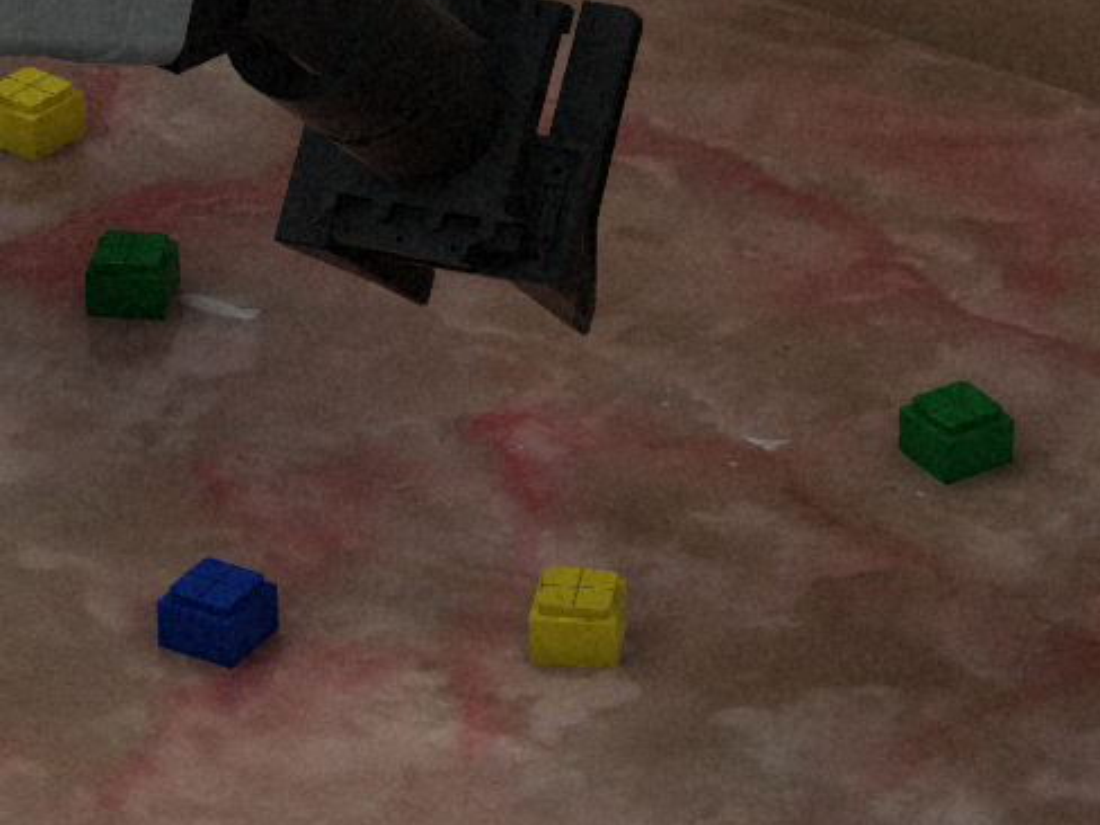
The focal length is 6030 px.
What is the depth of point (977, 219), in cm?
248.3
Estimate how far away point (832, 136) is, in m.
2.544
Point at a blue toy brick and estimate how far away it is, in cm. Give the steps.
Location: (242, 616)
Edge pixels: (165, 595), (274, 631)
Size in pixels = sqrt((274 - 165)^2 + (631 - 595)^2) = 115 px
Real size ≈ 4.4 cm
Depth = focal length * real size / size in pixels = 6030 * 4.4 / 115 = 230.7 cm
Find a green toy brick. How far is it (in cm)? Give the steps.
Location: (118, 280)
Edge pixels: (129, 319), (134, 232)
Size in pixels = sqrt((134 - 129)^2 + (319 - 232)^2) = 87 px
Real size ≈ 3.6 cm
Depth = focal length * real size / size in pixels = 6030 * 3.6 / 87 = 249.5 cm
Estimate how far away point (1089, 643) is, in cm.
220.5
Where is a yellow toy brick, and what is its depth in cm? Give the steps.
Location: (560, 623)
Edge pixels: (575, 666), (581, 568)
Size in pixels = sqrt((581 - 575)^2 + (666 - 568)^2) = 98 px
Real size ≈ 3.7 cm
Depth = focal length * real size / size in pixels = 6030 * 3.7 / 98 = 227.7 cm
